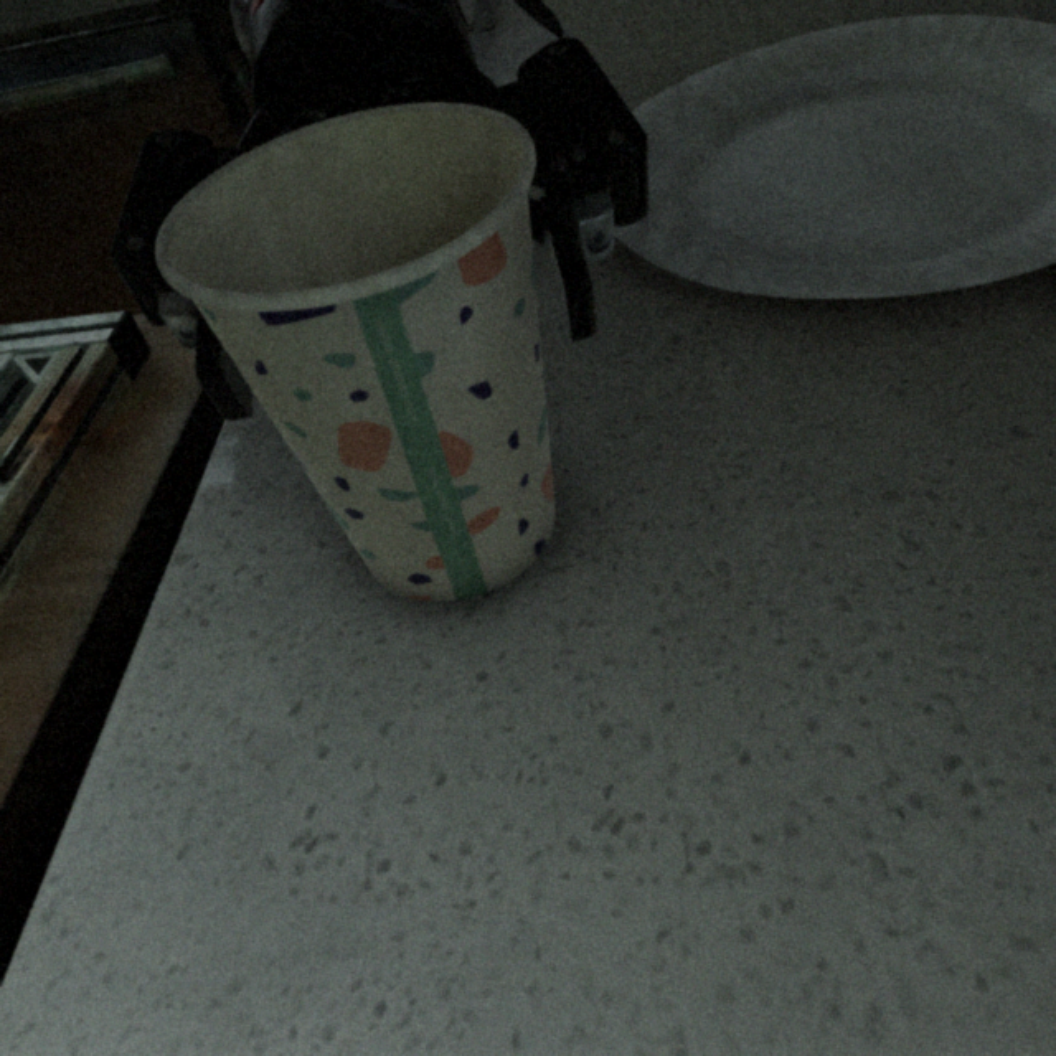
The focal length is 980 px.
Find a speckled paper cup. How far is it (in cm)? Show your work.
Location: (320, 241)
Opposite edges: (340, 115), (365, 562)
Size in pixels = √((365 − 340)² + (562 − 115)²) = 448 px
True size ≈ 11.8 cm
Depth = focal length × true size / size in pixels = 980 × 11.8 / 448 = 25.8 cm
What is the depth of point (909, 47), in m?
0.44
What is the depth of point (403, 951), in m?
0.21
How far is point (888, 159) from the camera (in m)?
0.40
